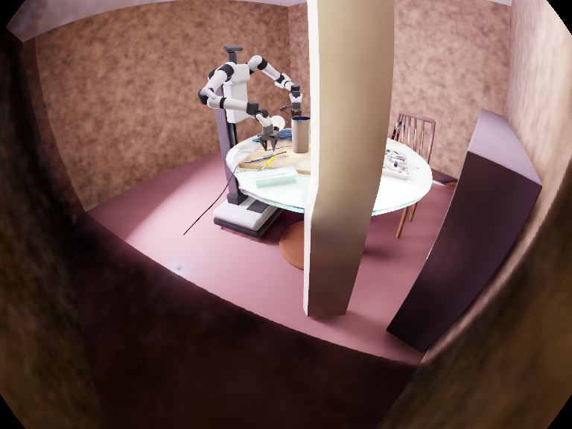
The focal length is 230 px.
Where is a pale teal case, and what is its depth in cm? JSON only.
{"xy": [282, 174], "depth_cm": 107.1}
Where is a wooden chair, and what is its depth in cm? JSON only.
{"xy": [432, 135], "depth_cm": 148.9}
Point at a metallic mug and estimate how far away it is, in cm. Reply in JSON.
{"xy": [302, 123], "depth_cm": 122.2}
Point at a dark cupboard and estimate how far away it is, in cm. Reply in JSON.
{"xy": [463, 257], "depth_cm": 66.6}
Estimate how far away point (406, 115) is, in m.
1.57
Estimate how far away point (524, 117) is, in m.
0.73
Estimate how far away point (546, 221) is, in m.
0.33
